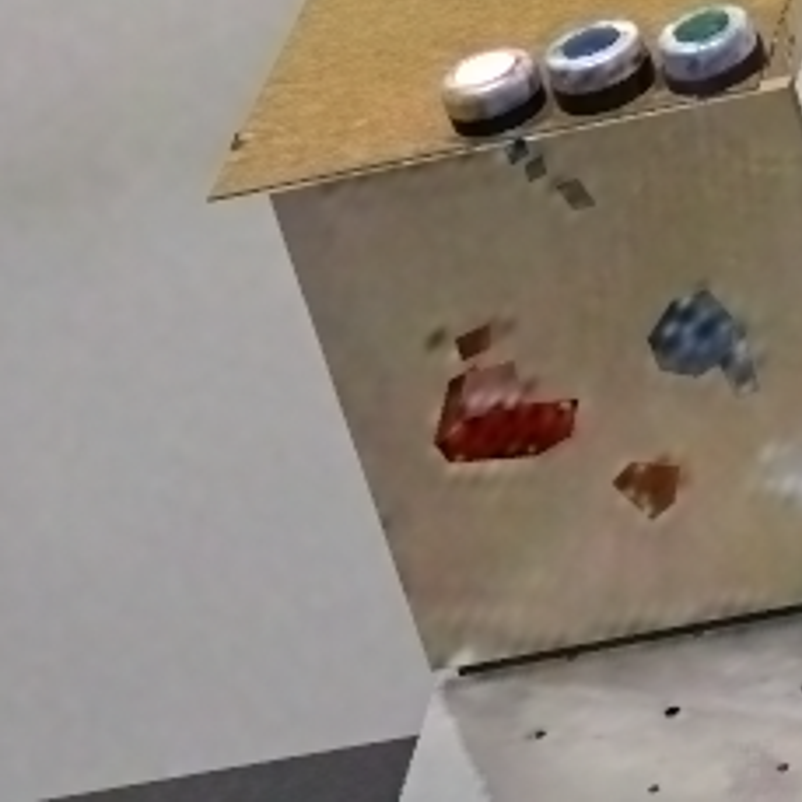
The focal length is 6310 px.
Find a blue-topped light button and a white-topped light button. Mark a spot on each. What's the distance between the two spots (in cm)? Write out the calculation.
Blue-topped light button: at (586, 78), depth ≈ 433.1 cm
White-topped light button: at (478, 92), depth ≈ 435.1 cm
Difference in the image plane ≈ 7.6 cm
Depth difference = 435.1 − 433.1 = 2.0 cm
Straight-line distance = √(difference in the image plane² + depth difference²) = √(7.6² + 2.0²) = 7.9 cm
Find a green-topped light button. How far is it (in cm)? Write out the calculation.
Pixel: (730, 54)
Edge pixels: (662, 66), (759, 34)
Apparent span = √((759 − 662)² + (66 − 34)²) = 102 px
Real span ≈ 7.0 cm
Distance from the camera = focal length × real span ÷ apparent span = 6310 × 7.0 ÷ 102 = 433.0 cm
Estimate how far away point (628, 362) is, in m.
4.423
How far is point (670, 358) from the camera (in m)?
4.416
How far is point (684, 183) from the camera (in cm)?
434.9
